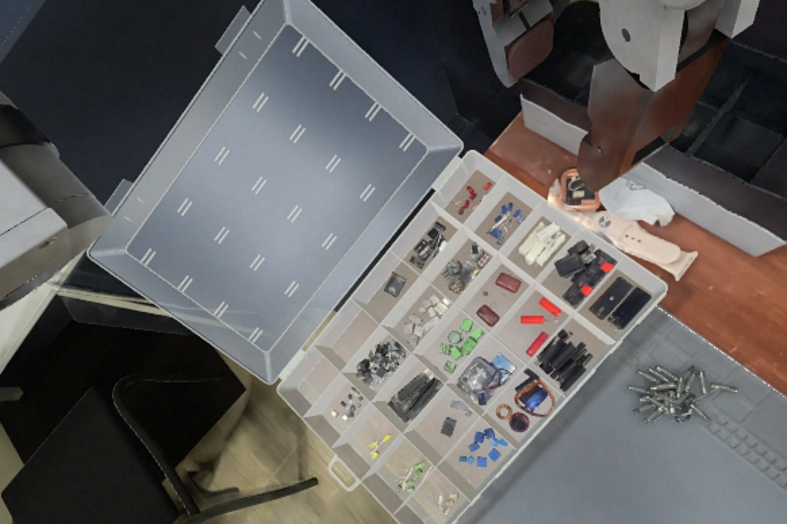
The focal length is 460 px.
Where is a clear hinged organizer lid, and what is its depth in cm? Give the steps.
Position in the image: (318, 174)
Endpoints: (163, 311), (369, 56)
Size in the image = √((369 - 163)² + (311 - 56)²) = 328 px
True size ≈ 33.2 cm
Depth = focal length · true size / size in the image = 460 · 33.2 / 328 = 46.6 cm
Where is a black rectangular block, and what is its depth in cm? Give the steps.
Position in the image: (613, 299)
Endpoints: (595, 315), (627, 281)
Size in the image = √((627 - 595)² + (315 - 281)²) = 47 px
True size ≈ 4.3 cm
Depth = focal length · true size / size in the image = 460 · 4.3 / 47 = 42.1 cm
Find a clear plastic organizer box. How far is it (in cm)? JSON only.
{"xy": [357, 330], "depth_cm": 52.2}
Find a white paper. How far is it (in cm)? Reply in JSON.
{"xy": [617, 200], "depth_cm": 44.6}
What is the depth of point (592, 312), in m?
0.442
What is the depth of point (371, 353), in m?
0.498
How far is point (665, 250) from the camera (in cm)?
42.6
